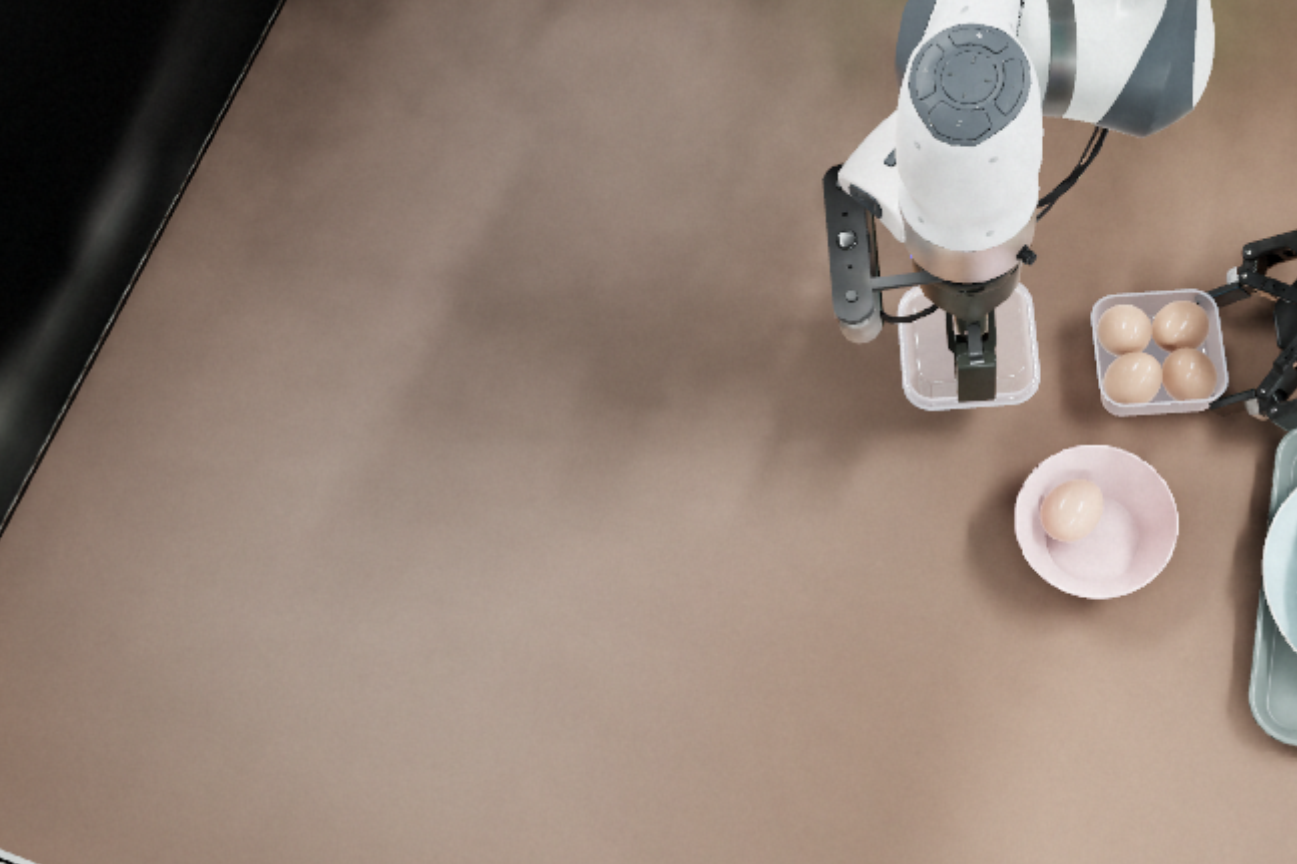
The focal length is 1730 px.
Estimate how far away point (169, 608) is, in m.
1.375
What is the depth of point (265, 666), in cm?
134.7
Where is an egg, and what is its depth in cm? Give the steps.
Location: (1065, 504)
Endpoints: (1048, 534), (1096, 486)
Span in pixels = sqrt((1096 - 1048)**2 + (534 - 486)**2) = 68 px
Physical span ~ 5.1 cm
Distance = focal length * physical span / span in pixels = 1730 * 5.1 / 68 = 129.8 cm
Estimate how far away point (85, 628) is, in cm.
137.7
